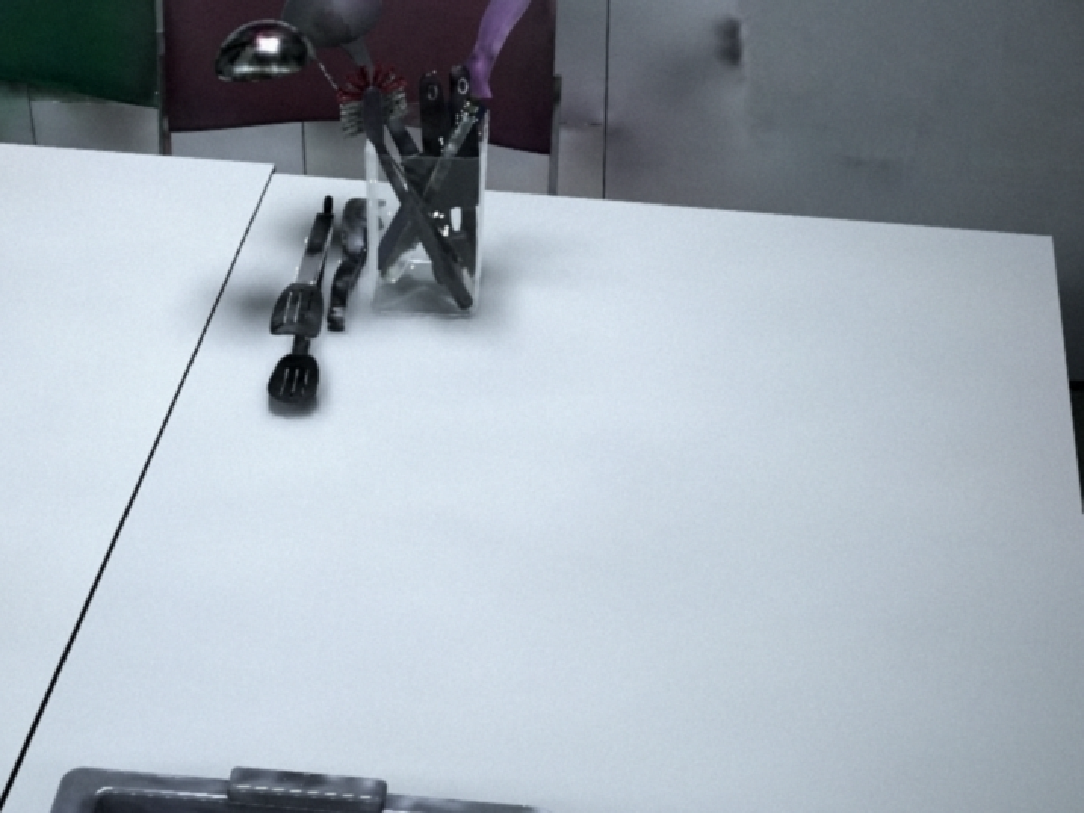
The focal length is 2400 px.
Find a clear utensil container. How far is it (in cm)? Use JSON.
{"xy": [415, 239], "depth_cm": 211.8}
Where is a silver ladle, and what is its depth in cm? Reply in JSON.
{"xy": [250, 46], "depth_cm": 202.4}
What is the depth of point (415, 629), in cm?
180.0
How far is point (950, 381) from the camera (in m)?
2.063
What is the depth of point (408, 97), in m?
2.911
